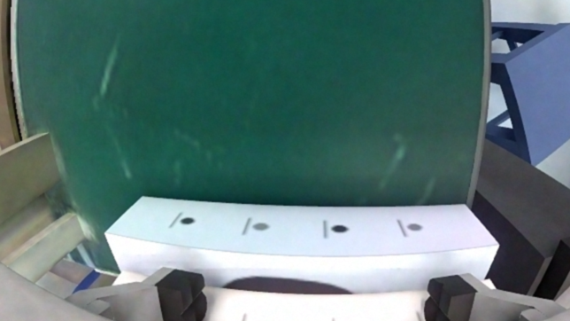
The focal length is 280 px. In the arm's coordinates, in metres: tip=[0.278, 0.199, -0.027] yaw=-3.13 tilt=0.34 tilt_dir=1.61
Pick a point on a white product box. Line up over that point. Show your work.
White product box: at (377, 241)
Where the gripper would land: (316, 281)
Offset right in the image ≈ 0.022 m
Offset up in the image ≈ 0.013 m
Image right, in the arm's axes = (cos(yaw), sin(yaw)) = (cos(-3.13), sin(-3.13)) = (-1.000, -0.012)
Image up, in the arm's axes = (-sin(yaw), cos(yaw)) = (0.012, -1.000)
Move = offset right × image right + offset up × image up = 0.022 × (-1.000, -0.012) + 0.013 × (0.012, -1.000) = (-0.022, -0.013) m
New position = tip + move = (0.278, 0.199) + (-0.022, -0.013) = (0.256, 0.186) m
Distance to move = √((-0.022)² + (-0.013)²) = 0.026 m
Already lined up (within 0.02 m)? 0.026 ≥ 0.02, so no
